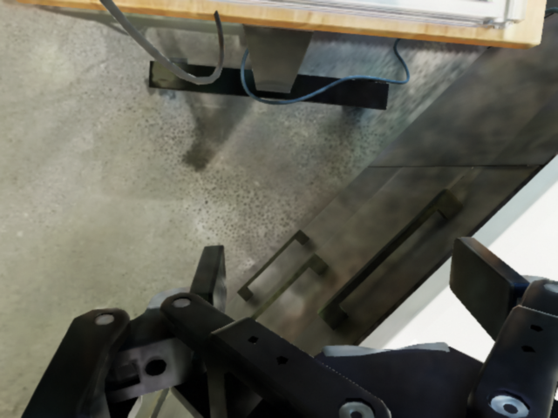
Q: What's the along-axis gap between the gripper tips and the spot at pixel (x=364, y=297)? In meters, please.
A: Approx. 0.298 m
Q: Say the depth of the spot at pixel (x=360, y=338). In meters, please.
A: Approx. 0.450 m
Q: Robot, how far forward along the gripper's axis is the spot at pixel (x=546, y=187) from your fingertips? In meters, please.
A: Approx. 0.216 m
Q: How far must the arm move sideways so the gripper is aligned with the spot at pixel (x=546, y=187)? In meters, please.
A: 0.238 m to the right
Q: What's the left-right and up-down distance between where the gripper is pointing and the spot at pixel (x=364, y=297)? In meters, please.
A: 0.094 m to the right, 0.202 m down
